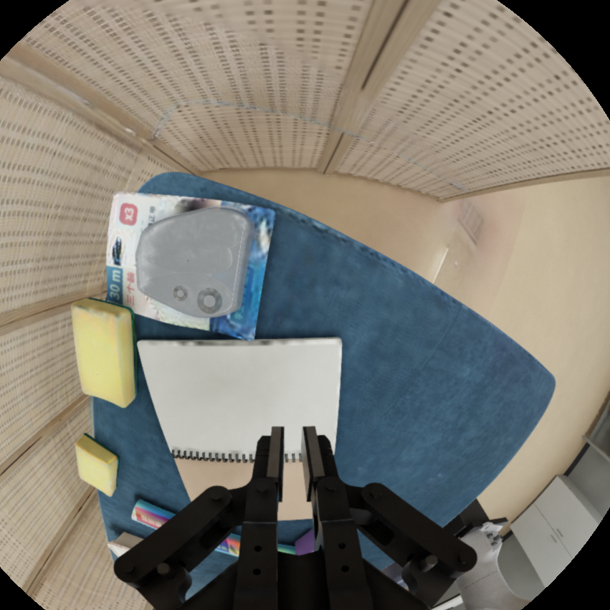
(1) For this image, is the camera closer to the yellow sponge at (x=96, y=335) or not, when compared with the spot at (x=106, y=172)?
Solution: Yes
(2) What is the distance between the camera and the spot at (x=125, y=332)? (in mm)
Solution: 217 mm
(3) What distance is the spot at (x=396, y=359) from the camera at? (in mm)
Solution: 263 mm
(4) how far away is the spot at (x=155, y=394) from the camera in this shot
(in mm)
Solution: 248 mm
(5) What's the distance between the yellow sponge at (x=96, y=335) and the spot at (x=125, y=332)? (in mm)
Solution: 33 mm
(6) Depth reading at the spot at (x=348, y=401)? (in mm)
Solution: 271 mm
(7) Note to self: check how much farther the spot at (x=17, y=290) is from the camera than the spot at (x=323, y=282). (in mm)
Solution: 65 mm
(8) The spot at (x=17, y=290) from the spot at (x=396, y=359), distance? (in mm)
Solution: 704 mm
